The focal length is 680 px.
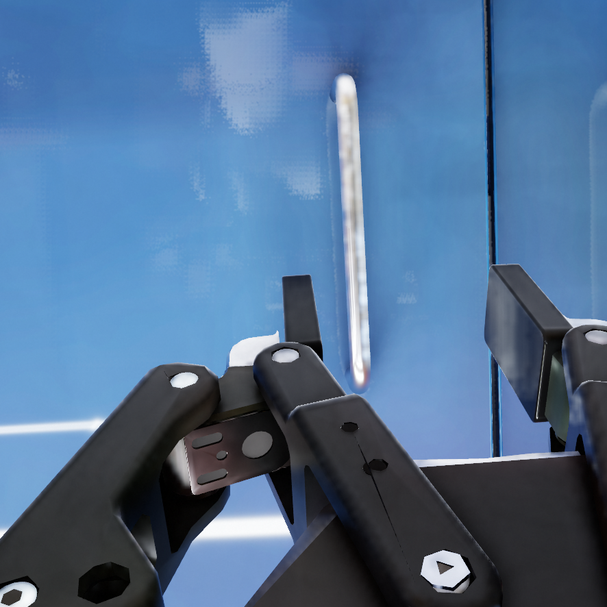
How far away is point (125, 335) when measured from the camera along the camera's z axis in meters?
0.253

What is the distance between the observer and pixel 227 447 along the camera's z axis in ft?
0.390

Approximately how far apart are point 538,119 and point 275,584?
0.714ft

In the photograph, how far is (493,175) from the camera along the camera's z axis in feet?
0.832

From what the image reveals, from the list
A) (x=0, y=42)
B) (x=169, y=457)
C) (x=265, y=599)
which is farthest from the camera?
(x=0, y=42)

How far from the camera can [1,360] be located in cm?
25.3

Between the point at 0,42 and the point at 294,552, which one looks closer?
the point at 294,552

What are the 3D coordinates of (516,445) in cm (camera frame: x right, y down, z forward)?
(8.2, 5.5, 26.3)

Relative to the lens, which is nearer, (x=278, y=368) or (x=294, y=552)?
(x=294, y=552)

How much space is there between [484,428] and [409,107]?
0.402 feet

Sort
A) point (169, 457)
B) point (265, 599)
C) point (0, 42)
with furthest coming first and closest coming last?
point (0, 42) → point (169, 457) → point (265, 599)

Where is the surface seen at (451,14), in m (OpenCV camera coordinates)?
(0.053, -0.103, 0.244)

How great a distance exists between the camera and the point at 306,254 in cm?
25.1

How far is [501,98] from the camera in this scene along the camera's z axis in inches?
9.86

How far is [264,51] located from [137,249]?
0.085 metres

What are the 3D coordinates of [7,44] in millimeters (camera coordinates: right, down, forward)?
(-105, -92, 241)

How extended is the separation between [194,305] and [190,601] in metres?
0.115

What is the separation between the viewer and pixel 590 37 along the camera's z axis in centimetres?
24.9

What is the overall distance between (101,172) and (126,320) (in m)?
0.055

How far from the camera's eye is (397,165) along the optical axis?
0.816 ft

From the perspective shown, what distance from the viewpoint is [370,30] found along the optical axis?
0.800 ft

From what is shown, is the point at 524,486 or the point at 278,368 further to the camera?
the point at 278,368
